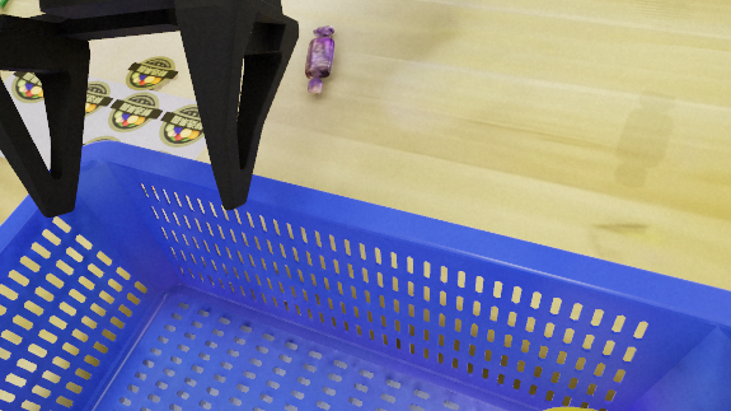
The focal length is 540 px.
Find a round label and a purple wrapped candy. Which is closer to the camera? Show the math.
Round label: at (155, 75), depth ≈ 49.9 cm
Purple wrapped candy: at (318, 57), depth ≈ 45.3 cm
Compare the depths: 45.3 < 49.9
Answer: purple wrapped candy
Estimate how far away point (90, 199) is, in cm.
29.9
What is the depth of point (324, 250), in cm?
25.6
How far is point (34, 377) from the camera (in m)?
0.285
